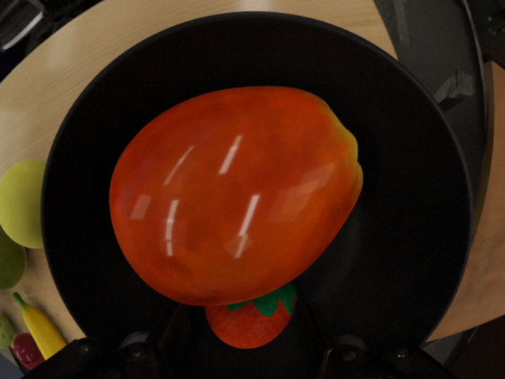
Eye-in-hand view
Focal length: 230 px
Aligning the claw with the yellow banana located at x=49, y=329 in the tool frame takes 216 millimetres left and 103 millimetres down.
In the tool frame, the spot at pixel x=43, y=59 is offset from the fingertips by 176 millimetres left, 167 millimetres up and 24 millimetres forward.
From the fingertips, the distance to the spot at pixel x=46, y=155 comes to 181 millimetres.
The gripper's remaining advance to be level with the yellow banana located at x=49, y=329 is 28 millimetres.
